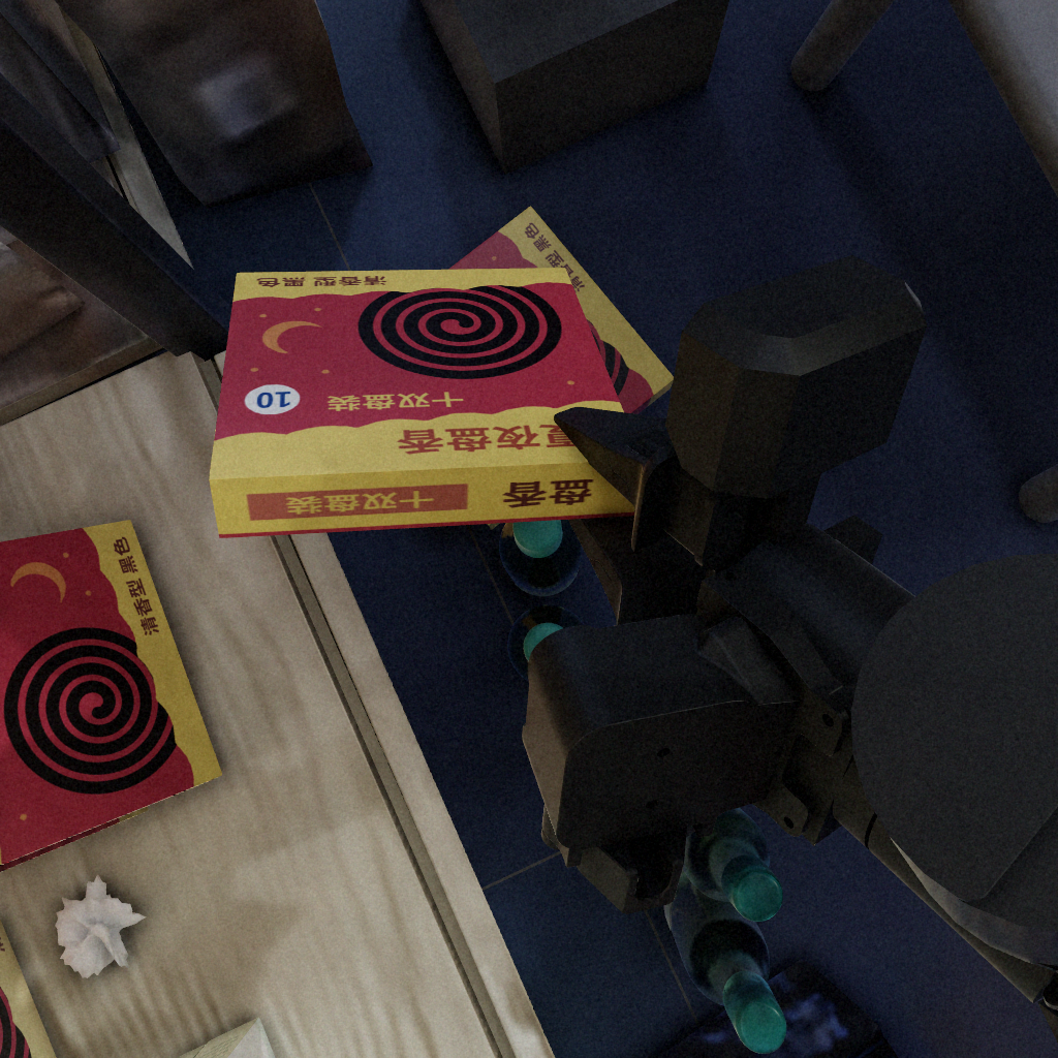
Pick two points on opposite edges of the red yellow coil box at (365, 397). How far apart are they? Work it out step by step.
Actual span ≈ 13.0 cm
Opposite edges: (218, 406), (612, 384)
Apparent span = √((612 - 218)² + (406 - 384)²) = 395 px
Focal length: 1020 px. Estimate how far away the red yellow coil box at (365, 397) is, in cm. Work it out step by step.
Depth = focal length · actual span / apparent span = 1020 · 13.0 / 395 = 33.6 cm
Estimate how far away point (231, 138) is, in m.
0.576
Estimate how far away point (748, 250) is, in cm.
62.7
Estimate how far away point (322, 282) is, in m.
0.395
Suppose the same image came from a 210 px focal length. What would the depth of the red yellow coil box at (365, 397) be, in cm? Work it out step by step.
Depth = focal length · actual span / apparent span = 210 · 13.0 / 395 = 6.9 cm
